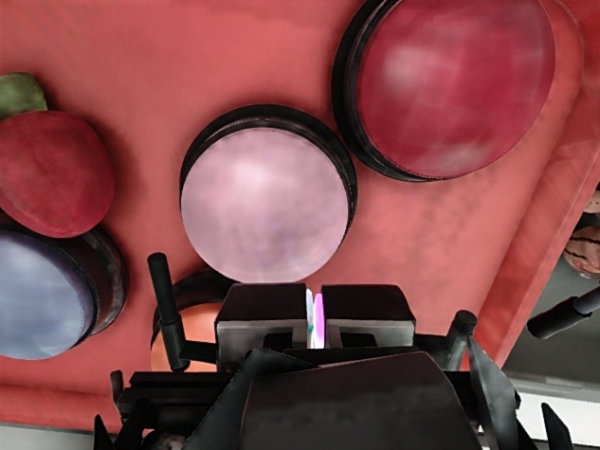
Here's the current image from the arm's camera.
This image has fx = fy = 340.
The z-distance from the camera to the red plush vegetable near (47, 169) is 5.1 inches.
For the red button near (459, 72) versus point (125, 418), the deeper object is the red button near (459, 72).
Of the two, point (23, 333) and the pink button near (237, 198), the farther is point (23, 333).
